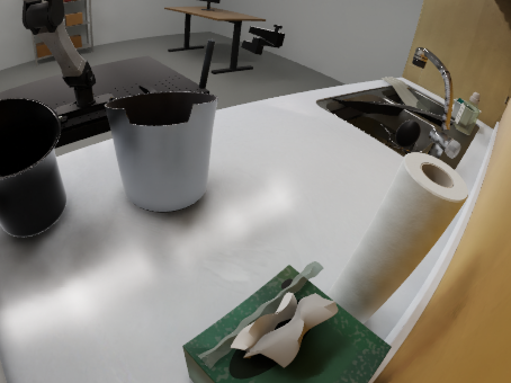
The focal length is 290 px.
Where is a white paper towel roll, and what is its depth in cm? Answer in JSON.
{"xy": [401, 213], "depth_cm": 20.0}
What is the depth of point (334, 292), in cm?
30.0
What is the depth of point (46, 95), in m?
0.930
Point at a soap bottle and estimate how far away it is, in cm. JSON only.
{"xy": [467, 121], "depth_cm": 88.1}
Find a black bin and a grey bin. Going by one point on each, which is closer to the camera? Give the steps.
Black bin: pixel (37, 186), depth ≈ 32.4 cm
Grey bin: pixel (172, 171), depth ≈ 38.0 cm
Comparison: 32.4 < 38.0
Closer: black bin
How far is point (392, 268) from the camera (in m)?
0.223
